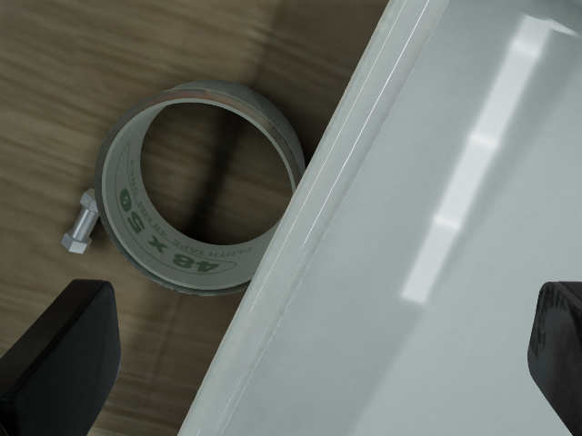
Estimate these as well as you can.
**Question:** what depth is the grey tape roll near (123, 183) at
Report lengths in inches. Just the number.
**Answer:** 9

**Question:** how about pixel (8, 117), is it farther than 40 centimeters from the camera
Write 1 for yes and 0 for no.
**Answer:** 0

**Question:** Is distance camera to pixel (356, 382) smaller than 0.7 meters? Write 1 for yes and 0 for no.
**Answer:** 1

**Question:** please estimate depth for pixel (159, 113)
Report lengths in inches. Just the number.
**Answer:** 10

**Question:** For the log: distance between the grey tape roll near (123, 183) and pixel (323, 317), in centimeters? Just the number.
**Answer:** 12

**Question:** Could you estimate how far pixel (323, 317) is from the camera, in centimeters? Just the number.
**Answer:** 28

